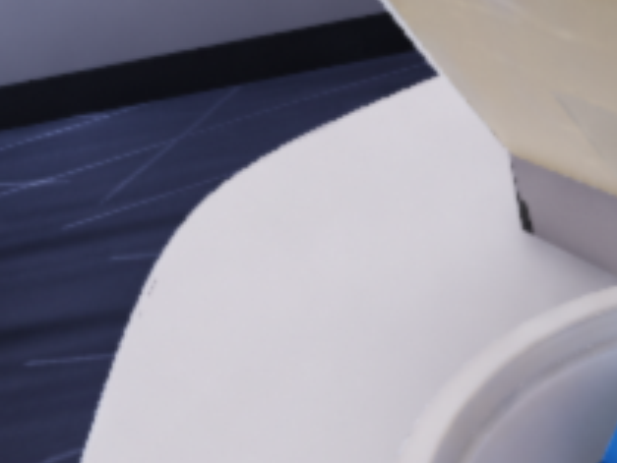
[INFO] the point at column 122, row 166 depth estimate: 213 cm
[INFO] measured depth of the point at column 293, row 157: 49 cm
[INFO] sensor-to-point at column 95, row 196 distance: 206 cm
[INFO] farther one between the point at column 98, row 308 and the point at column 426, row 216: the point at column 98, row 308
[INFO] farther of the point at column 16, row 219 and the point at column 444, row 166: the point at column 16, row 219
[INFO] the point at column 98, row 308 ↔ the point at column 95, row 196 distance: 36 cm
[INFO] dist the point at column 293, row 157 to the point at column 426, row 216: 9 cm
